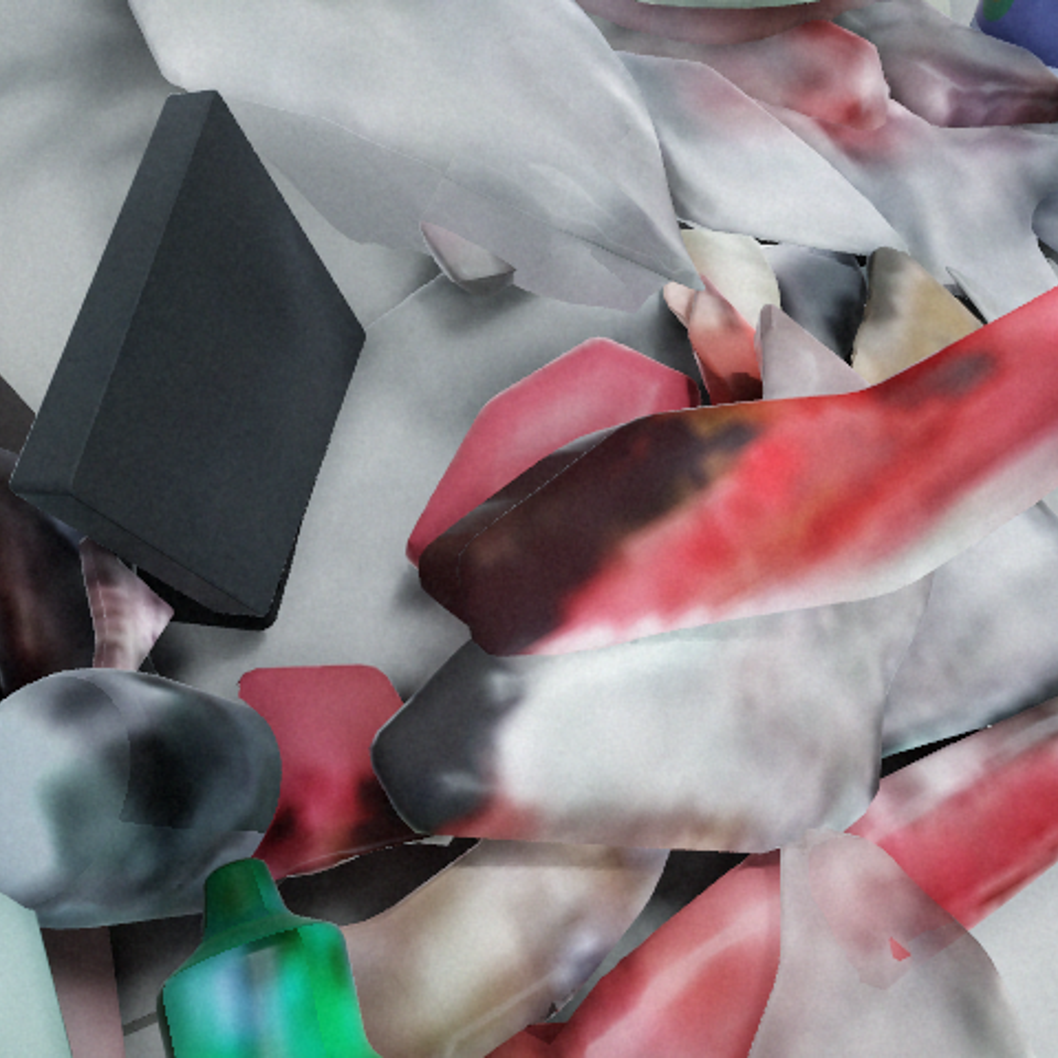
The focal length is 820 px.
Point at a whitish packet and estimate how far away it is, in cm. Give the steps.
Location: (651, 728)
Opposite edges: (379, 781), (883, 706)
Apparent size = √((883 - 379)² + (781 - 706)²) = 510 px
Real size ≈ 10.1 cm
Depth = focal length · real size / apparent size = 820 · 10.1 / 510 = 16.2 cm
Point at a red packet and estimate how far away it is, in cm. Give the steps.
Location: (933, 426)
Opposite edges: (826, 394), (891, 592)
Apparent size = √((891 - 826)² + (592 - 394)²) = 208 px
Real size ≈ 3.9 cm
Depth = focal length · real size / apparent size = 820 · 3.9 / 208 = 15.4 cm
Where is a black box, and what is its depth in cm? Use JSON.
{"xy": [184, 490], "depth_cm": 17.6}
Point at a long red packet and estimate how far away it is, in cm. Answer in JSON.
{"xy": [975, 823], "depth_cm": 16.7}
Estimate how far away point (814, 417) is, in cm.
15.3
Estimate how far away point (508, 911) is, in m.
0.151
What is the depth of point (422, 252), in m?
0.294
